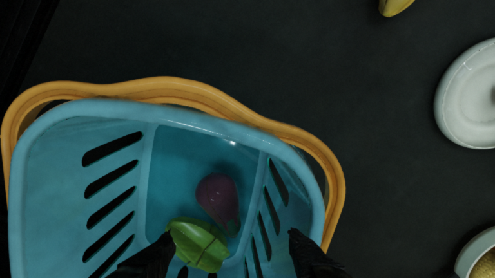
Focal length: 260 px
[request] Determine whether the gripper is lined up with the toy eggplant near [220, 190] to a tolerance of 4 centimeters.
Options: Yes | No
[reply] No
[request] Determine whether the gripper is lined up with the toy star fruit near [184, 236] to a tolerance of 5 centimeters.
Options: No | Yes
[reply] No
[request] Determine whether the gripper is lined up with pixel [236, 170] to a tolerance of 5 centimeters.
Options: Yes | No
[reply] No
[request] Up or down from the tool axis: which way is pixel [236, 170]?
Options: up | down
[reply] down
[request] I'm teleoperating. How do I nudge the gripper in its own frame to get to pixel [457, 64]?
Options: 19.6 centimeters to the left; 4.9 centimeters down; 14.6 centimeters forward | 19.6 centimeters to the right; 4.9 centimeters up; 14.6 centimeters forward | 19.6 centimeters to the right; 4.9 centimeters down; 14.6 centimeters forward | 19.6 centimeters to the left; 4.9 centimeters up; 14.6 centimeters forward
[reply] 19.6 centimeters to the right; 4.9 centimeters up; 14.6 centimeters forward
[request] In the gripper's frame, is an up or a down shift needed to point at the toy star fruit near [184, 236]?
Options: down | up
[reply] down
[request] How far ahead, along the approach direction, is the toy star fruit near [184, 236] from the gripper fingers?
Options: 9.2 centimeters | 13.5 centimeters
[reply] 9.2 centimeters
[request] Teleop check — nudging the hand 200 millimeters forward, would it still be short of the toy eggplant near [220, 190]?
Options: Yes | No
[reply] No
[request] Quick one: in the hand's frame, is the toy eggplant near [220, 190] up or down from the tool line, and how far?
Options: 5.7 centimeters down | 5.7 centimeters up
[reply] 5.7 centimeters down
